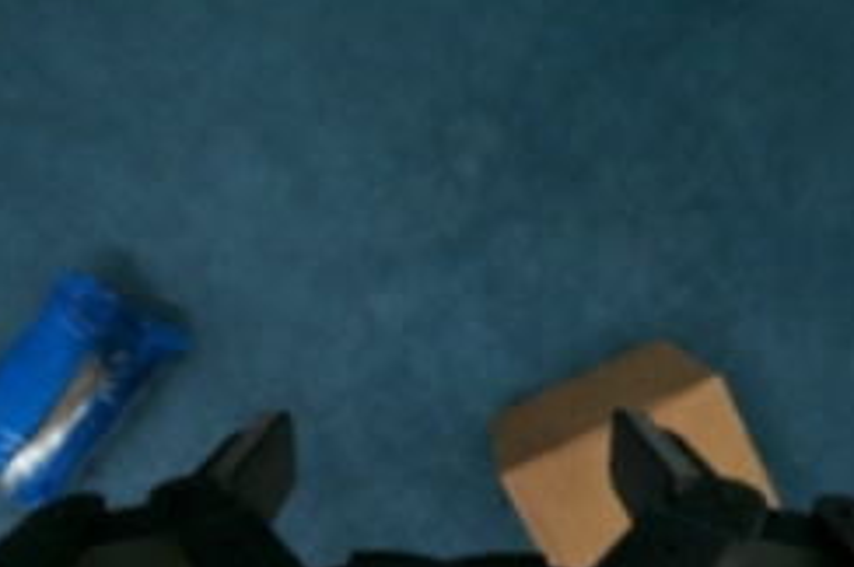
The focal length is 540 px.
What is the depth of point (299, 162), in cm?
24.3
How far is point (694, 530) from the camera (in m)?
0.079
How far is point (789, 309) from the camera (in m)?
0.245
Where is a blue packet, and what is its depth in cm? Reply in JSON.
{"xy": [96, 383], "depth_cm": 23.5}
